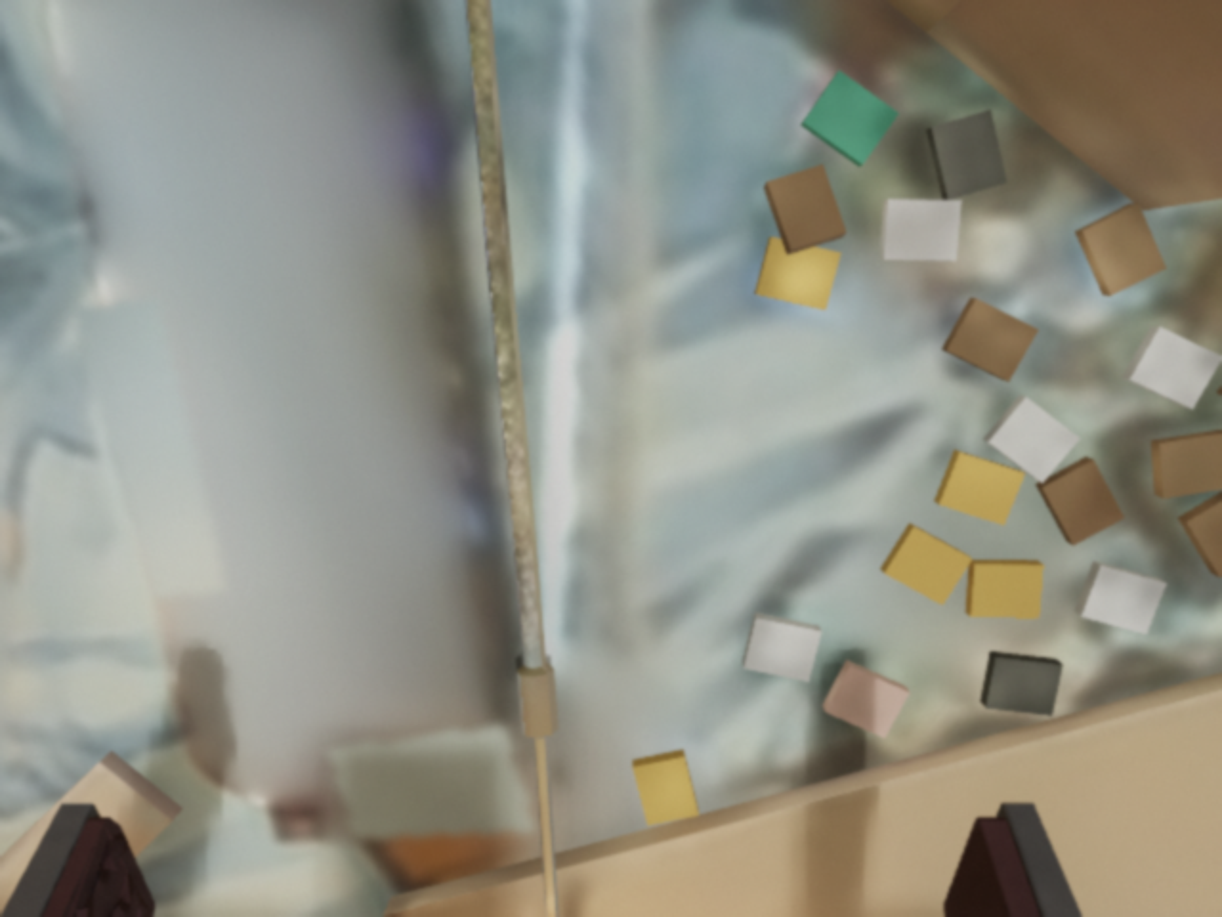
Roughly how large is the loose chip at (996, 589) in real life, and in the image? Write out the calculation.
Actual size ≈ 1.2 cm
Edges: (966, 589), (1042, 589)
Apparent size = 1042 - 966 = 76 px
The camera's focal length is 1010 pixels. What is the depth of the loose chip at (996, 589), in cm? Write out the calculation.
Distance = focal length · actual size / apparent size = 1010 · 1.2 / 76 = 15.9 cm
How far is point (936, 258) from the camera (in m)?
0.149
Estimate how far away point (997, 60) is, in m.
0.138
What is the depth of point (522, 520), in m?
0.154
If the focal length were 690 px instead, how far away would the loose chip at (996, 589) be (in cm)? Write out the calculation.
Distance = focal length · actual size / apparent size = 690 · 1.2 / 76 = 10.9 cm
